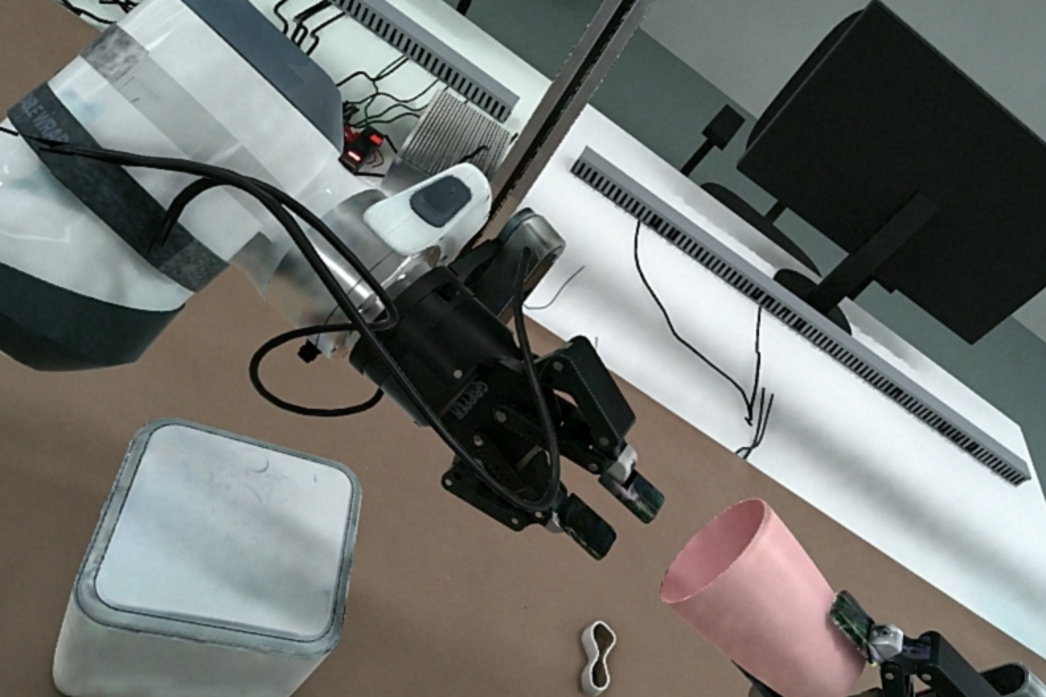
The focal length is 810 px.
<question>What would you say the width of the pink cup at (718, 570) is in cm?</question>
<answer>7.0 cm.</answer>
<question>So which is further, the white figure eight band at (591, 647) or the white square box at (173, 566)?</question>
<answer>The white figure eight band.</answer>
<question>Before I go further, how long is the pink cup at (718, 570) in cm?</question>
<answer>12.2 cm.</answer>
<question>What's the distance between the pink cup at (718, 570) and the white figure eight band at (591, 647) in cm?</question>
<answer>29.9 cm.</answer>
